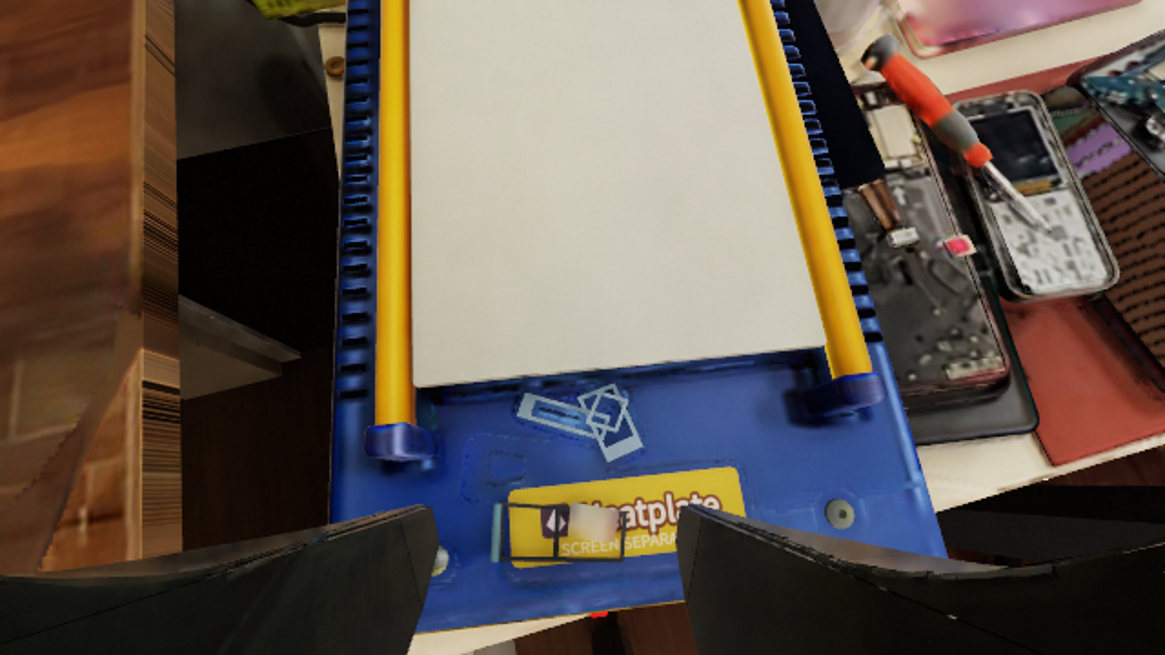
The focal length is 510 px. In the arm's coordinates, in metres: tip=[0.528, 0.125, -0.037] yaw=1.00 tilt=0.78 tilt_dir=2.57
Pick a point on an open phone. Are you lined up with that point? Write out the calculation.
Open phone: at (1069, 251)
Where the gripper would land if lowered straight down: (562, 493)
Gap right in the picture ≈ 0.236 m
Gap up in the picture ≈ 0.109 m
Picture right, in the arm's axes = (cos(yaw), sin(yaw)) = (cos(1.00), sin(1.00)) = (0.540, 0.841)
Picture up, in the arm's axes = (-sin(yaw), cos(yaw)) = (-0.841, 0.540)
Move = gap right * picture right + gap up * picture up = 0.236 * (0.540, 0.841) + 0.109 * (-0.841, 0.540) = (0.036, 0.257) m
New position = tip + move = (0.528, 0.125) + (0.036, 0.257) = (0.564, 0.382) m
Distance to move = sqrt(0.036^2 + 0.257^2) = 0.260 m
Lined up (within 0.02 m)? 0.260 >= 0.02, so no
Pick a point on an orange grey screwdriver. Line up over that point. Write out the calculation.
Orange grey screwdriver: at (880, 51)
Where the gripper would land if lowered straight down: (562, 493)
Gap right in the picture ≈ 0.153 m
Gap up in the picture ≈ 0.209 m
Picture right, in the arm's axes = (cos(yaw), sin(yaw)) = (cos(1.00), sin(1.00)) = (0.540, 0.841)
Picture up, in the arm's axes = (-sin(yaw), cos(yaw)) = (-0.841, 0.540)
Move = gap right * picture right + gap up * picture up = 0.153 * (0.540, 0.841) + 0.209 * (-0.841, 0.540) = (-0.093, 0.242) m
New position = tip + move = (0.528, 0.125) + (-0.093, 0.242) = (0.435, 0.367) m
Distance to move = sqrt((-0.093)^2 + 0.242^2) = 0.259 m
Lined up already (within 0.02 m)? 0.259 >= 0.02, so no
